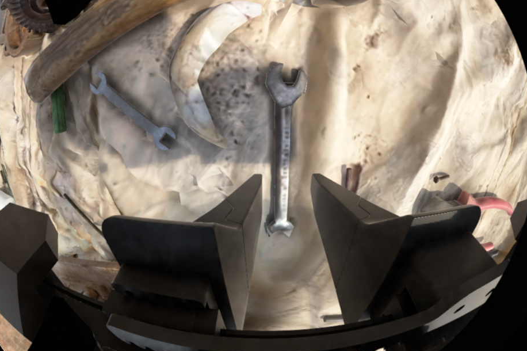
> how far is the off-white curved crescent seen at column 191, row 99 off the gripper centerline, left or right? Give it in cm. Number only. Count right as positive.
-5.2
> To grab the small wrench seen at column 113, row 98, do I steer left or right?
left
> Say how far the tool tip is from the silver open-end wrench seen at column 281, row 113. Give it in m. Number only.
0.049
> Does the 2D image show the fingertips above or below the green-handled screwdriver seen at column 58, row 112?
below
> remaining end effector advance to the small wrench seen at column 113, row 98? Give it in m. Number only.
0.036
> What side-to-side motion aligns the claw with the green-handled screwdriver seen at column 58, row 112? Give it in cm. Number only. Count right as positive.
-20.1
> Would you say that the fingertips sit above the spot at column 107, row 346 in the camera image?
yes
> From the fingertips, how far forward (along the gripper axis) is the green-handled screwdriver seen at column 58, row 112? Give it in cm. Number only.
4.5
